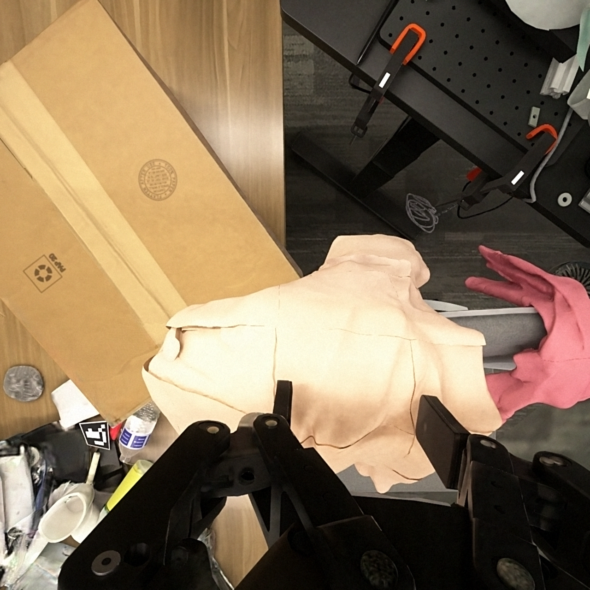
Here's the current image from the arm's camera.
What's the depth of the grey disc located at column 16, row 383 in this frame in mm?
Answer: Around 755 mm.
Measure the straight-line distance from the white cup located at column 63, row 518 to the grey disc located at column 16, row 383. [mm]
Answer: Just about 312 mm.
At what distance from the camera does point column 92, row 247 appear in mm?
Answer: Point column 92, row 247 sits about 468 mm away.
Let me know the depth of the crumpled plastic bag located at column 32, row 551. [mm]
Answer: About 752 mm.
